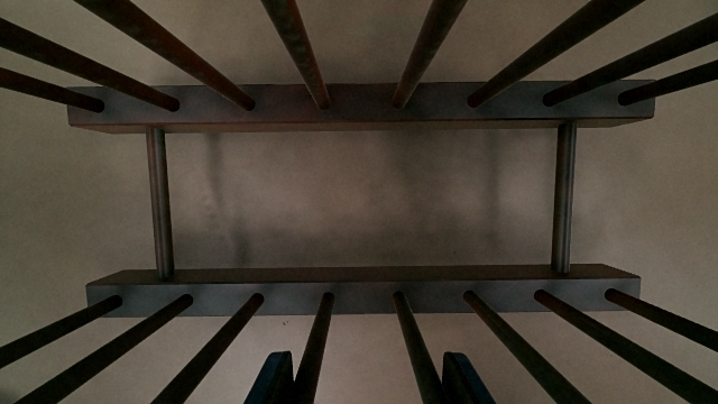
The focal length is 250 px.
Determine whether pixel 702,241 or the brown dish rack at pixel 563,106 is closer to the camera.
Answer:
The brown dish rack at pixel 563,106.
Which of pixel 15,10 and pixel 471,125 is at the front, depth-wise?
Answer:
Pixel 471,125.
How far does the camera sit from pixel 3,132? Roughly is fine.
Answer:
0.17 metres.
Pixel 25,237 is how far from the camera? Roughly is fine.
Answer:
0.18 metres.
